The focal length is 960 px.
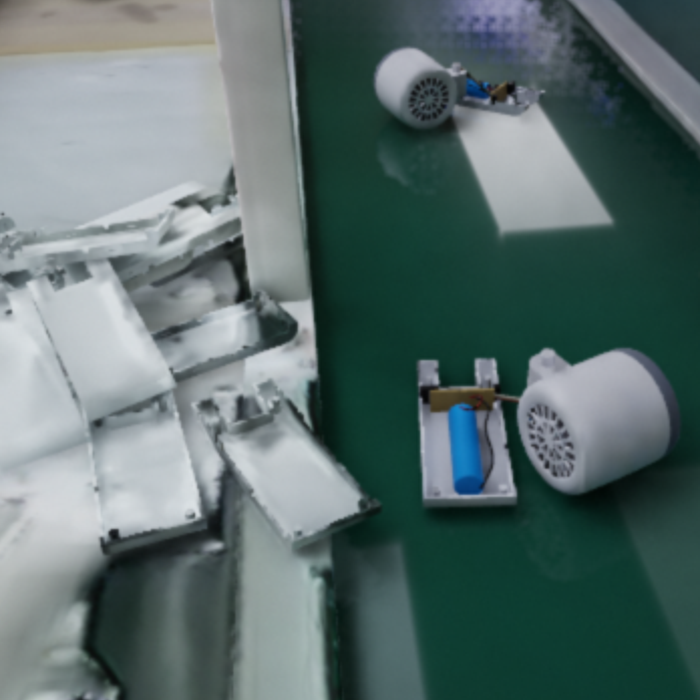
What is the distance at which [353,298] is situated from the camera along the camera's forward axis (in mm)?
578

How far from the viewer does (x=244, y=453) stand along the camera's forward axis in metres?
0.433

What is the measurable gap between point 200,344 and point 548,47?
0.606 m

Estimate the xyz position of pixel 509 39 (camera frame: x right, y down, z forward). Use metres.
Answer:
(0.165, -0.320, 0.978)

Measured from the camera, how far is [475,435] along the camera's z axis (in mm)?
446

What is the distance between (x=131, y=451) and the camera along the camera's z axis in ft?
1.440

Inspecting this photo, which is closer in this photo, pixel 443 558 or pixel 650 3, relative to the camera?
pixel 443 558

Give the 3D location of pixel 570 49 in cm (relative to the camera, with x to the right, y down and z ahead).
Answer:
(22.1, -30.1, 94.5)

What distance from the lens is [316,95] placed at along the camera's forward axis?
0.863 metres

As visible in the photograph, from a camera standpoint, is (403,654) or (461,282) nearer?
(403,654)

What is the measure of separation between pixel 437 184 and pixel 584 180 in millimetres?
109

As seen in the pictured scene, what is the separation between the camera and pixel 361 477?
0.447m

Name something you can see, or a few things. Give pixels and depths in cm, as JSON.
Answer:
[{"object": "white fan", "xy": [592, 425], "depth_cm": 39.6}]

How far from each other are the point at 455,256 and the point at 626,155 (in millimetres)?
209

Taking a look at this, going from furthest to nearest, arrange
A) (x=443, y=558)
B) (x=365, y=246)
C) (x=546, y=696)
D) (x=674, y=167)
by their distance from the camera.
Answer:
1. (x=674, y=167)
2. (x=365, y=246)
3. (x=443, y=558)
4. (x=546, y=696)

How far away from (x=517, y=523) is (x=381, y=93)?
0.471 meters

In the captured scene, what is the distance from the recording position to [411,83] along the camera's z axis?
0.753 m

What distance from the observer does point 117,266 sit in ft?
1.712
